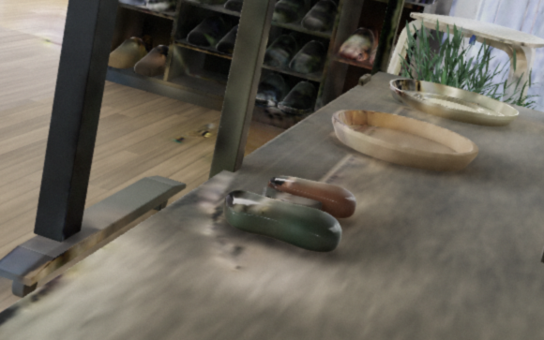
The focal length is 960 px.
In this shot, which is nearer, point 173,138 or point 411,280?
point 411,280

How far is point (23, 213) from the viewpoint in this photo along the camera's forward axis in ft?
6.143

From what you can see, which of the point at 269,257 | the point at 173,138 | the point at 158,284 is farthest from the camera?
the point at 173,138

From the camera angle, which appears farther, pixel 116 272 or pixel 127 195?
pixel 127 195

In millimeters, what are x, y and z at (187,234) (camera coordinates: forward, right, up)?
(749, -66, -51)

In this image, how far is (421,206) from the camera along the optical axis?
966 mm

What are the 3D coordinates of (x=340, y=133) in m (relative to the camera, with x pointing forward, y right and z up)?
(1.145, 0.080, 0.043)

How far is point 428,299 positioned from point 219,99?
2361 millimetres

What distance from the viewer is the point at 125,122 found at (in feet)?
8.857

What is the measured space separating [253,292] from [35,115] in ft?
6.599

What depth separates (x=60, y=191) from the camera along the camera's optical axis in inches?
61.63

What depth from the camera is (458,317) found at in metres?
0.707

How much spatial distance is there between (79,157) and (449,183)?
0.704m

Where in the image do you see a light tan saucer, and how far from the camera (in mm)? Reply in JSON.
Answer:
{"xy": [428, 144], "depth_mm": 1207}

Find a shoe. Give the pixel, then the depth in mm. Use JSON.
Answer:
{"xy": [315, 57], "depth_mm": 3023}

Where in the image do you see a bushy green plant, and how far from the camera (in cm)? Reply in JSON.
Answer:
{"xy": [450, 82], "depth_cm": 202.7}

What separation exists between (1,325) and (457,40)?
58.18 inches

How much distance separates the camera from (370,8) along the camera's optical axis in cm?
320.3

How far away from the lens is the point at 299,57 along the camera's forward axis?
2996mm

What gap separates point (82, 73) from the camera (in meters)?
1.510
